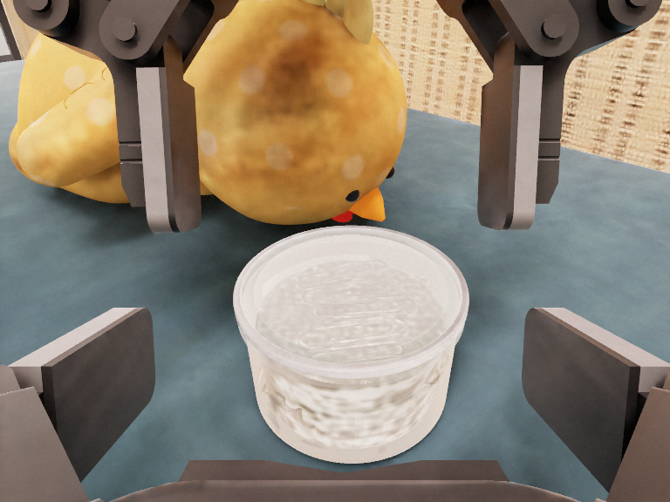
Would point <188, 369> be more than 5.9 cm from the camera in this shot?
yes
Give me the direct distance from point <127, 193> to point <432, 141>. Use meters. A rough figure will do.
about 0.24 m
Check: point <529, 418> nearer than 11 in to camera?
yes
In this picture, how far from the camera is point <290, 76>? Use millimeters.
about 155 mm
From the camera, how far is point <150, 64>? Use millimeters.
about 106 mm
